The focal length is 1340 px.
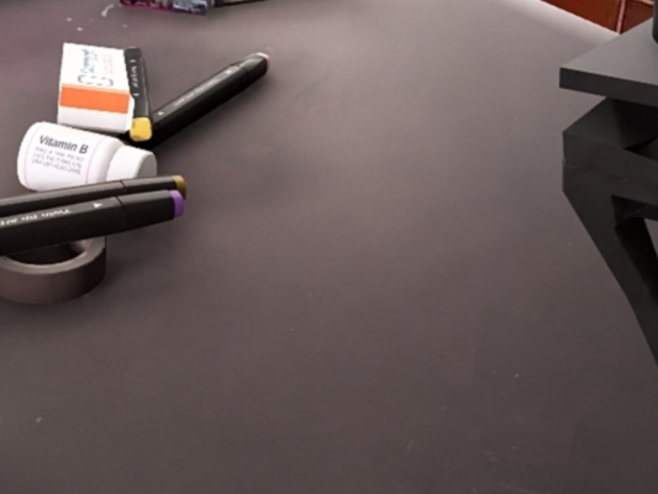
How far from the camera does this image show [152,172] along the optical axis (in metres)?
0.65

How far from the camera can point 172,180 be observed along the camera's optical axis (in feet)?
2.04

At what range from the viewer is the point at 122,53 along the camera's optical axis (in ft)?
2.48

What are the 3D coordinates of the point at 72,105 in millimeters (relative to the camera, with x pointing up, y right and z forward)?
(70, -127, 655)

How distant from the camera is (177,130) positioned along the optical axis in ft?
2.36

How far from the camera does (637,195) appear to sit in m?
0.36

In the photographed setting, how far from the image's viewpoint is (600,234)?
378 mm

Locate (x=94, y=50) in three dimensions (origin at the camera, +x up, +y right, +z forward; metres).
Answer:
(0.112, -0.133, 0.754)

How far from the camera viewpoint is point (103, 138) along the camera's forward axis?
64.1cm

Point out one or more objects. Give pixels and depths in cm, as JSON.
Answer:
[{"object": "dark tape roll", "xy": [90, 272], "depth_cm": 58.4}, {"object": "black marker", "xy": [3, 240], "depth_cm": 57.1}]

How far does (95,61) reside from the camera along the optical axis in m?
0.72
